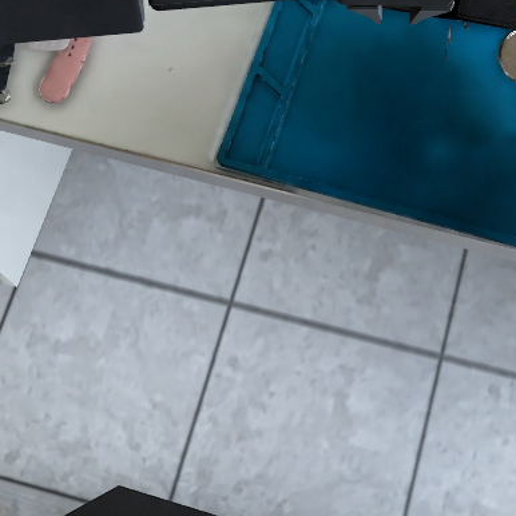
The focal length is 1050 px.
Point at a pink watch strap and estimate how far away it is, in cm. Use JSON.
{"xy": [72, 63], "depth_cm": 75.6}
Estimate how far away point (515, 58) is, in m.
0.753
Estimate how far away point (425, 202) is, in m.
0.715
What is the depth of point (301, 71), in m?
0.753
